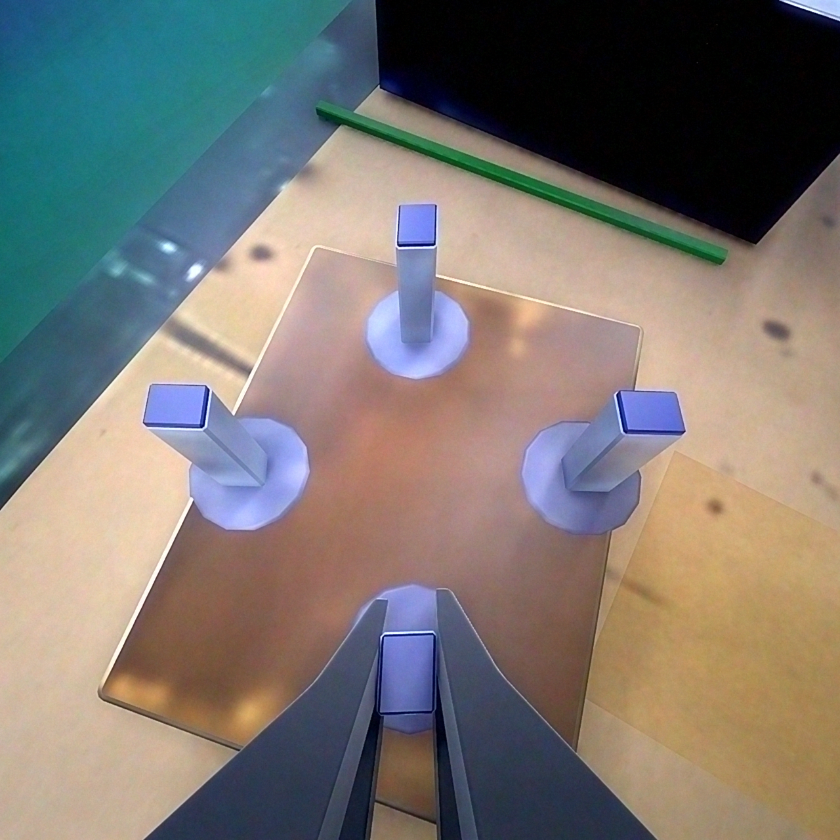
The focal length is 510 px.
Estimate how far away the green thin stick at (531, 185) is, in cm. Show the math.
Physical size ≈ 19.4 cm
Endpoints: (316, 105), (726, 258)
Size in the image = sqrt((726 - 316)^2 + (258 - 105)^2) = 438 px
Distance from the camera = focal length * physical size / size in the image = 510 * 19.4 / 438 = 22.6 cm
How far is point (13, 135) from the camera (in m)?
0.242
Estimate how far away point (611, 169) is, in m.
0.220
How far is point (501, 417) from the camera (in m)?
0.150
